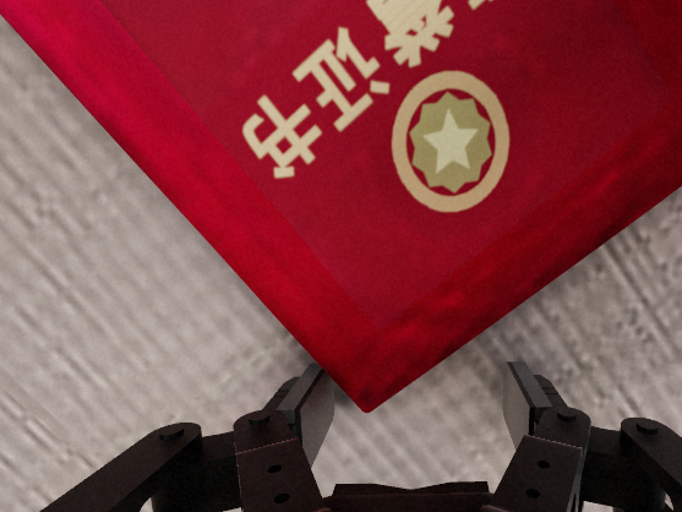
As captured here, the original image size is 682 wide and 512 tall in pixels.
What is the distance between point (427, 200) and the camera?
0.13 meters

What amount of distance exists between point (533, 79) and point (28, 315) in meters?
0.19

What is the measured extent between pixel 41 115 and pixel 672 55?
195 millimetres

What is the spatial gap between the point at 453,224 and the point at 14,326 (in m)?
0.16

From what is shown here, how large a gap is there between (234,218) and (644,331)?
14.4cm

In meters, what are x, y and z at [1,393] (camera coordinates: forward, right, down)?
(0.190, -0.120, 0.053)

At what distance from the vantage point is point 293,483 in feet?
0.25

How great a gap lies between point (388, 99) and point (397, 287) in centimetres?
5.6

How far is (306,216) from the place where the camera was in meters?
0.14

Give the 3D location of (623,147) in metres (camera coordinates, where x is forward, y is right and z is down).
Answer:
(0.110, 0.084, -0.033)

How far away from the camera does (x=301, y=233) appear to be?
137 millimetres

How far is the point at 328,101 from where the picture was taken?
129 mm

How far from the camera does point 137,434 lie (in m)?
0.18

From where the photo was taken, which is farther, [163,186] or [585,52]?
[163,186]

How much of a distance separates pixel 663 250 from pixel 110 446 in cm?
21.9

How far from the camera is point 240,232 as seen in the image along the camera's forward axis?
0.14 metres

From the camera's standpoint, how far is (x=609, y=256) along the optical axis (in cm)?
12.7

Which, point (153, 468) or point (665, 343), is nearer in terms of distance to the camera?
point (153, 468)

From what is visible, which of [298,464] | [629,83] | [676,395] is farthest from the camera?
[676,395]

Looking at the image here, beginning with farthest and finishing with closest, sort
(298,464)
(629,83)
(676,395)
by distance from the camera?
(676,395) > (629,83) > (298,464)

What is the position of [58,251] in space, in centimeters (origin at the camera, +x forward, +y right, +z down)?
(17.4, -9.2, 0.0)

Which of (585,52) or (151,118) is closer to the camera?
(585,52)

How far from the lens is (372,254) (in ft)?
0.44
